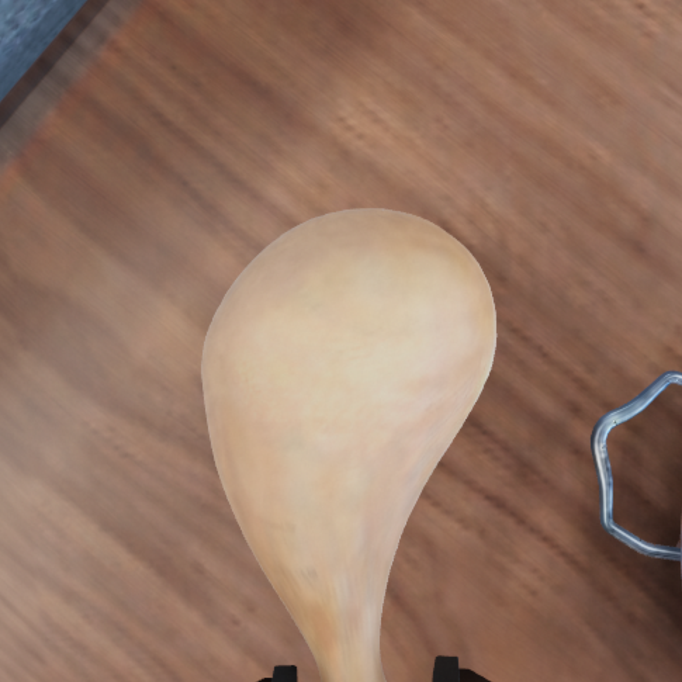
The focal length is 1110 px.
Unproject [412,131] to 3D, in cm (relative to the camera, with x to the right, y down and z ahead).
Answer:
(1.7, -4.9, 25.5)

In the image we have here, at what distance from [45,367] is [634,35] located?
0.512ft

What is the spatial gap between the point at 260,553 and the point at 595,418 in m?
0.103

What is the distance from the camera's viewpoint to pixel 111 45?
0.854ft

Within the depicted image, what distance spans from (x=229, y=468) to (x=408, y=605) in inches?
3.63

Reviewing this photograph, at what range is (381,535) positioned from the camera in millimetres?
173

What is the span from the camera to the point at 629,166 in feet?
0.824

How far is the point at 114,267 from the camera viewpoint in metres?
0.259

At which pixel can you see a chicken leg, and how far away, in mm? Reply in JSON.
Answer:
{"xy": [315, 328], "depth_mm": 165}

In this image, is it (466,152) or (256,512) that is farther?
(466,152)

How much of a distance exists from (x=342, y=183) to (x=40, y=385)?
83mm

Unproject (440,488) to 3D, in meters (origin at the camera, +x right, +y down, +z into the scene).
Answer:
(0.022, 0.032, 0.253)

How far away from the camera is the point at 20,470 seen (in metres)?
0.260

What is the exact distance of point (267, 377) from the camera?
0.168m

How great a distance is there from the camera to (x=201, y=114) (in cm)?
25.9

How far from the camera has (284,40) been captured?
25.7 cm

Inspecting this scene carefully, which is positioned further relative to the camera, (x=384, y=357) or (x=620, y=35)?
(x=620, y=35)
